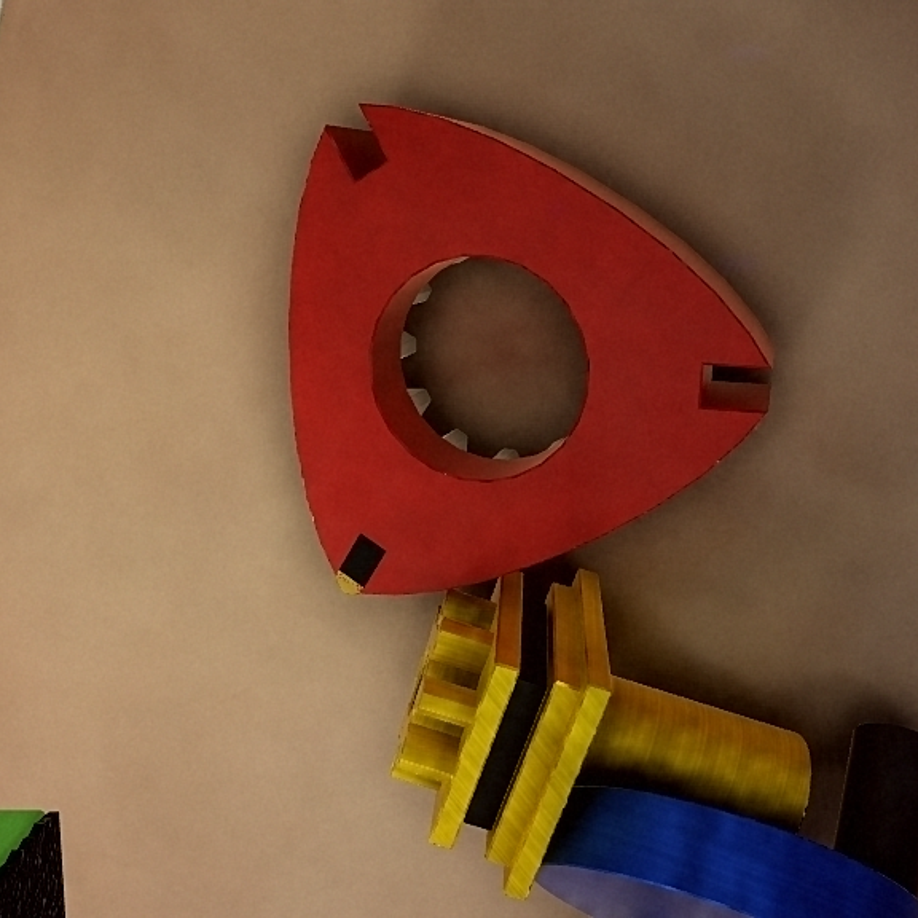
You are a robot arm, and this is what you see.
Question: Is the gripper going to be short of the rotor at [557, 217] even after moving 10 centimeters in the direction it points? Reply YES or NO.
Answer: NO

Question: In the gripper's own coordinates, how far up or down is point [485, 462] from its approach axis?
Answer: up by 3.1 centimeters

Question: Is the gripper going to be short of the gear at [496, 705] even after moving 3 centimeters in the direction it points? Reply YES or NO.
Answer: YES

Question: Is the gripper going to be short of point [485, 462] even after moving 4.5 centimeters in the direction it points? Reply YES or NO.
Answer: YES

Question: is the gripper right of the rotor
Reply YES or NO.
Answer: NO

